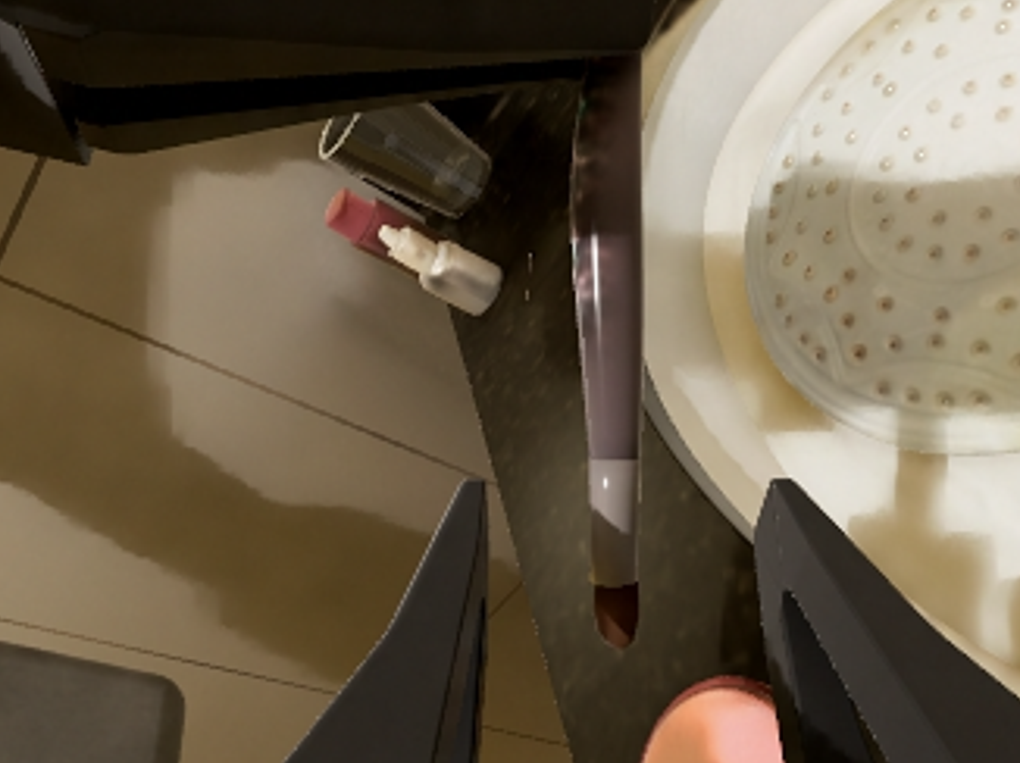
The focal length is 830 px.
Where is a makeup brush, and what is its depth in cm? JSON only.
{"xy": [617, 470], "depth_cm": 12.2}
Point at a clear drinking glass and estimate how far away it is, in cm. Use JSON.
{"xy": [370, 142], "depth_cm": 48.4}
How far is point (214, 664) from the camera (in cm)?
88.1
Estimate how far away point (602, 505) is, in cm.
12.3
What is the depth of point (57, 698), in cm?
41.4
